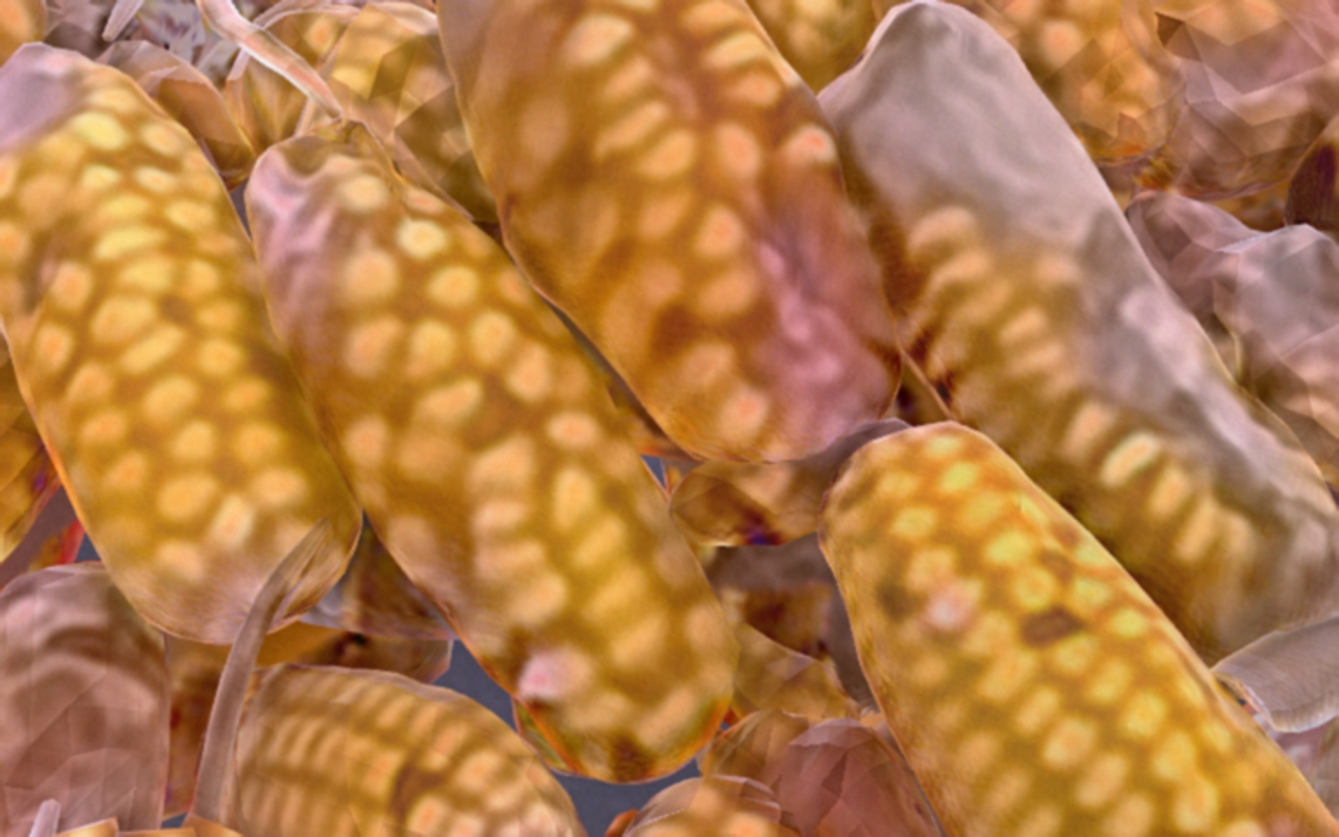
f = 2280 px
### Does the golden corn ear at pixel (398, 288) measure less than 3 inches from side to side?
Yes

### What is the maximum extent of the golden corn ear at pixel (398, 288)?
3.3 inches

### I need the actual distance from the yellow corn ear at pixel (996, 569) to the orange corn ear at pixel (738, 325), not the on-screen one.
1.7 inches

